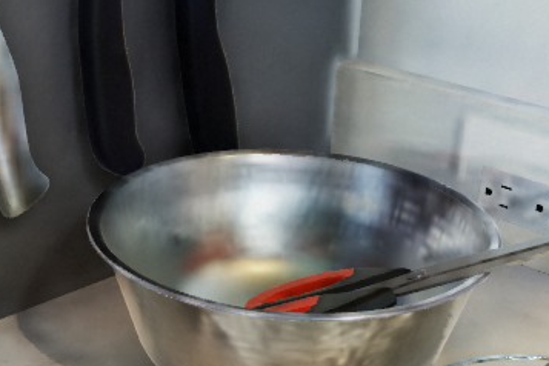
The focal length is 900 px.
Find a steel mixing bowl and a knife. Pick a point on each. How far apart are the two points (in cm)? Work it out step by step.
Steel mixing bowl: at (229, 237), depth ≈ 51.4 cm
Knife: at (119, 157), depth ≈ 46.9 cm
Difference in the image plane ≈ 6.5 cm
Depth difference = 51.4 - 46.9 = 4.5 cm
Straight-line distance = sqrt(difference in the image plane^2 + depth difference^2) = sqrt(6.5^2 + 4.5^2) = 7.9 cm
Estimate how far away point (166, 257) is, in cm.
48.4
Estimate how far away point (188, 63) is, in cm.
49.3
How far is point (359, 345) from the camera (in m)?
0.370
